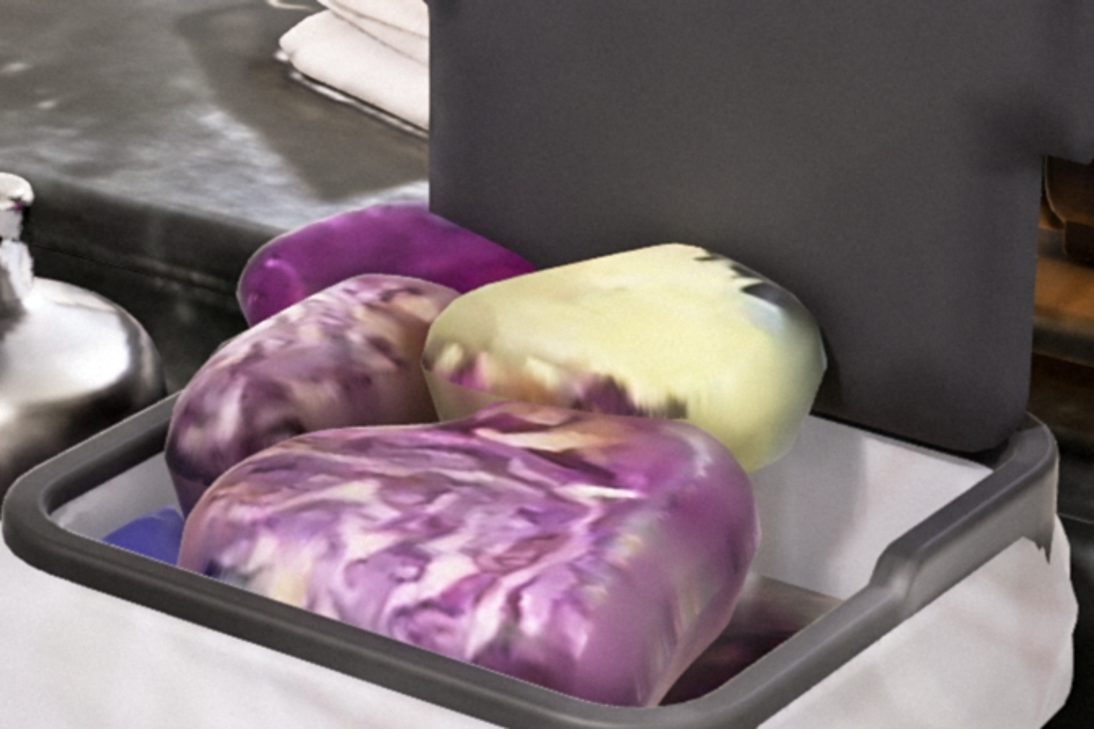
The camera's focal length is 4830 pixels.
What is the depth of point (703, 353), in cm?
103.7
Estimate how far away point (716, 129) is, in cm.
106.2
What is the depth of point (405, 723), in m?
0.954
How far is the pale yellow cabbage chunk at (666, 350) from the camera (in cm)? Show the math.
Actual span ≈ 8.5 cm
Edge pixels: (440, 313), (822, 376)
Span in the image = √((822 − 440)² + (376 − 313)²) = 387 px
Distance = focal length × actual span / span in the image = 4830 × 8.5 / 387 = 106.1 cm
